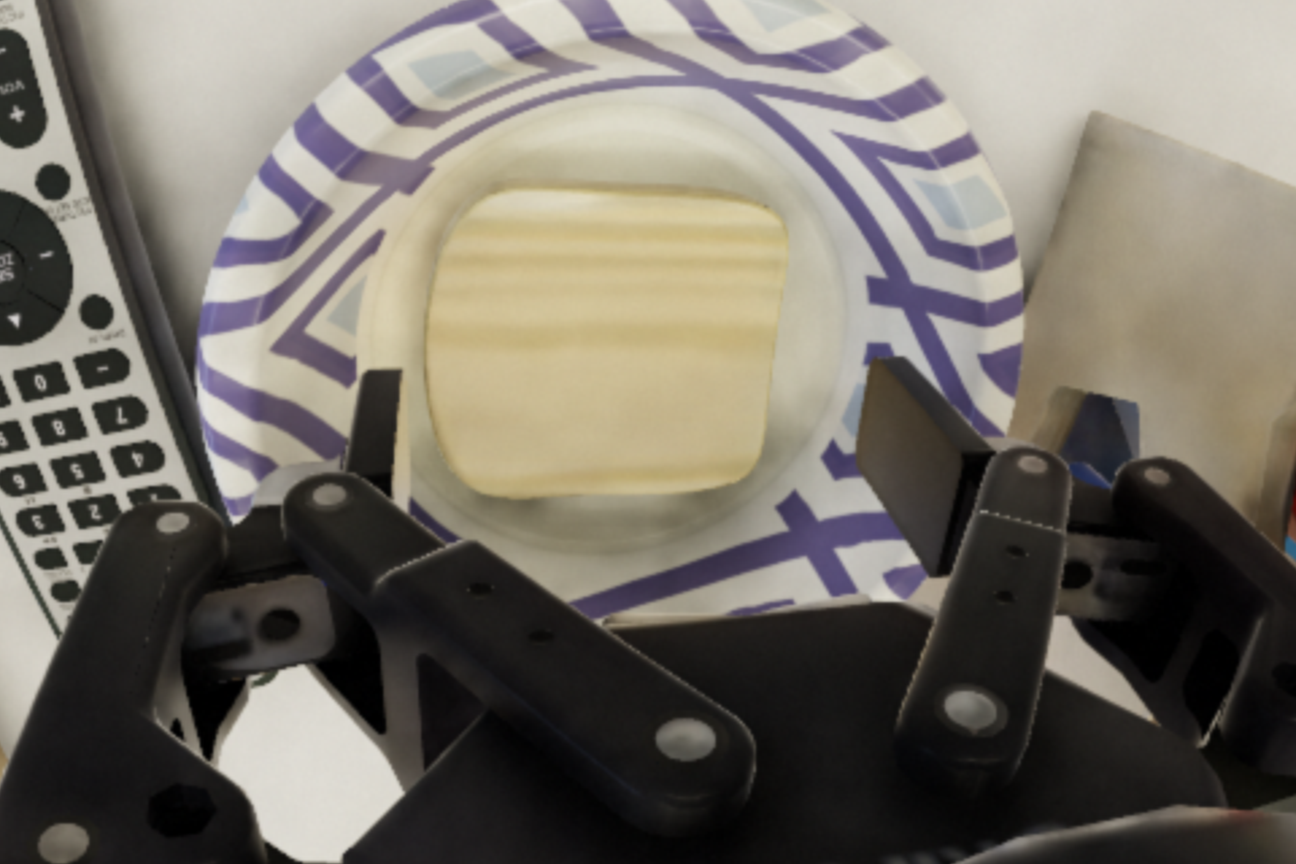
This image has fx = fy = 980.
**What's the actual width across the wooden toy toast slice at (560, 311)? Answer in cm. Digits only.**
6.9

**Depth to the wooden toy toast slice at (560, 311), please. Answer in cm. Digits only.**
18.5

